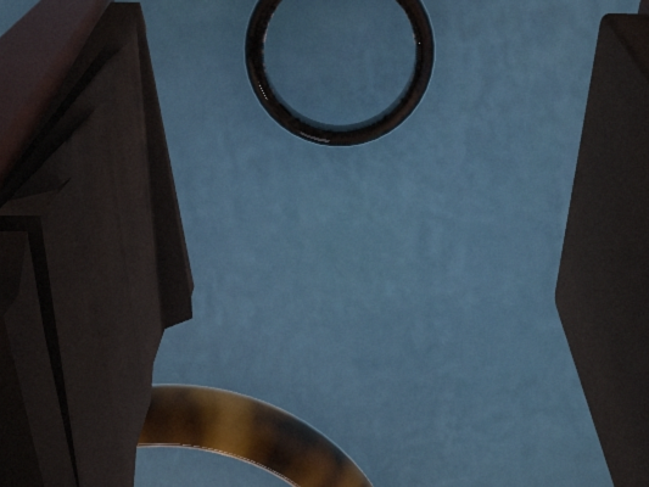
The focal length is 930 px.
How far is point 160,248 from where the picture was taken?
0.238 ft

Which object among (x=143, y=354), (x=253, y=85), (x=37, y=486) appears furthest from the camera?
(x=253, y=85)

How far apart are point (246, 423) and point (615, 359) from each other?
0.218ft

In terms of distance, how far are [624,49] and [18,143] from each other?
38 millimetres

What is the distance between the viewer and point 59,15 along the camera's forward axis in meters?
0.061

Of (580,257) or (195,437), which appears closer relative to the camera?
(580,257)

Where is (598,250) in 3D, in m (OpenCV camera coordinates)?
(0.019, 0.000, 0.065)

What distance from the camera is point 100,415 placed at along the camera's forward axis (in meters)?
0.053

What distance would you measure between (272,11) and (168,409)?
5.1 cm

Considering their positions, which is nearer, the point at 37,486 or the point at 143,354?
the point at 37,486

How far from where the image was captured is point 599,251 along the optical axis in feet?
0.213

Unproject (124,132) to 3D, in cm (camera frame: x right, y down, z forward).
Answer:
(-1.3, -0.7, 6.0)

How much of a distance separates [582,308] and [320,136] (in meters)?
0.049

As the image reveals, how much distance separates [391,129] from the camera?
4.38 inches

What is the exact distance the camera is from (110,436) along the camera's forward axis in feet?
0.181

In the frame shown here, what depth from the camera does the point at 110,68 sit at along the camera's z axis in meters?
0.055

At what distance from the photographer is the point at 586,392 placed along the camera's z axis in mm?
68
